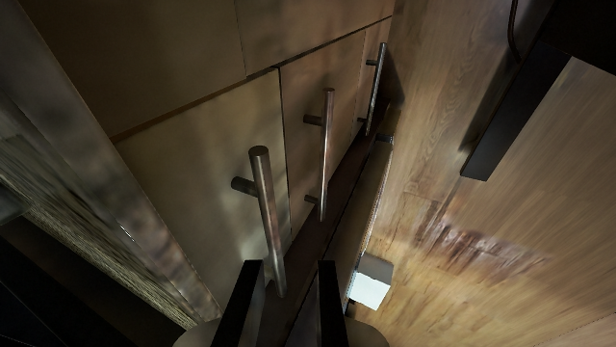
Q: Quick one: lateral offset from the jaws to the dark brown panel at pixel <342, 248> (centimeters)?
A: Right by 6.0 cm
Q: My hand camera: how far up or down to the drawer at pixel <304, 79> from my aim (centimeters)?
A: Up by 9.5 cm
Q: Which is the shorter reach from the fingertips, the surface at <10, 283> or the surface at <212, 271>?
A: The surface at <212, 271>
Q: Is the surface at <44, 271> less than 100 cm away from the gripper tips or not? Reply YES or NO.
A: YES
Q: Give the lateral move that would center the gripper on the drawer at pixel <304, 79>. Give it in centimeters.
A: Right by 0.4 cm
